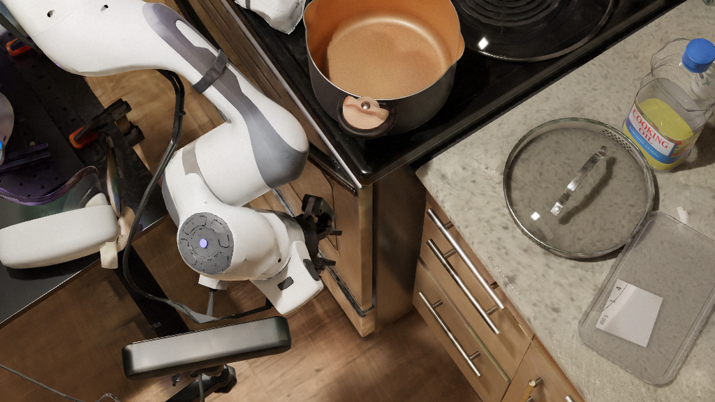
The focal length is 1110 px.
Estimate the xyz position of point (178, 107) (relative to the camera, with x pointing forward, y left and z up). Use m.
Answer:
(1.296, 0.209, 0.110)

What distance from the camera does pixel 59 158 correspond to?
1.809 m

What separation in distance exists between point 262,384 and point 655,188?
1106mm

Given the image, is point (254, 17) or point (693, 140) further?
point (254, 17)

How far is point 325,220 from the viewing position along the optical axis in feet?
4.980

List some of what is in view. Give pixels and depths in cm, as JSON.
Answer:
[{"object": "drawer", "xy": [451, 332], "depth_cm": 213.0}, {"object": "clear plastic lid", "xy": [651, 321], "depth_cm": 161.4}]

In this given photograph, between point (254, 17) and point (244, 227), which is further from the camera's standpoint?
point (254, 17)

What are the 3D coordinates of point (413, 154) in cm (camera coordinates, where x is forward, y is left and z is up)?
(169.3, -8.6, 7.1)

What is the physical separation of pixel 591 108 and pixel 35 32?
912mm

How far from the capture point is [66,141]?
71.89 inches

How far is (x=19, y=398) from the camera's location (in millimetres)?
2465

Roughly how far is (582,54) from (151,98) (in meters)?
1.303

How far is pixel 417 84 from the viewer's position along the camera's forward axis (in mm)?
1710

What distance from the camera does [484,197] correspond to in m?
1.698

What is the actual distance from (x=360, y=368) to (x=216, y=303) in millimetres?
364

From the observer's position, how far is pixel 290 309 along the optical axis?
1.368m

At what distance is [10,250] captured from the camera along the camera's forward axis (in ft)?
5.481

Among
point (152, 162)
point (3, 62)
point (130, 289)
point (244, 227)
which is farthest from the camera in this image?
point (152, 162)
